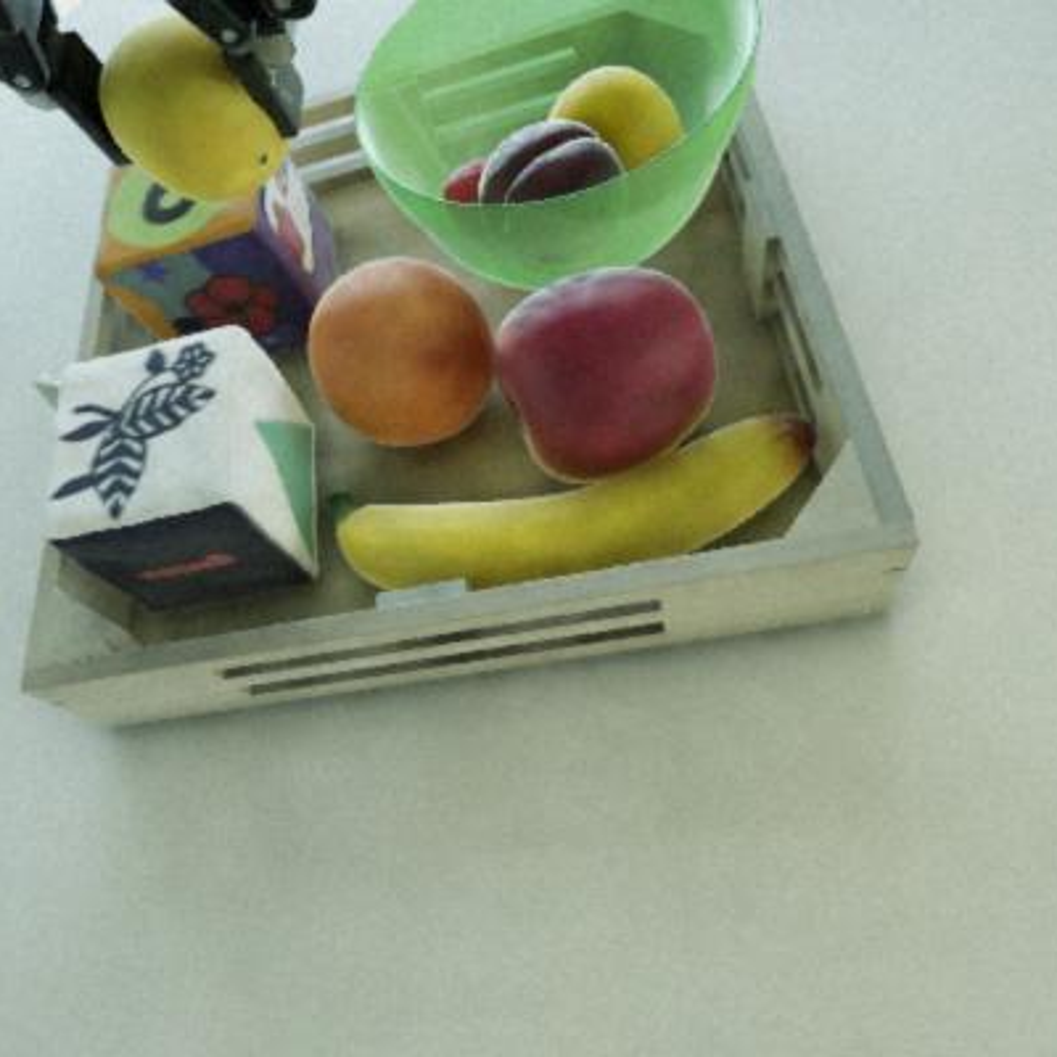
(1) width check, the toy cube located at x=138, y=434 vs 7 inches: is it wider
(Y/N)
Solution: N
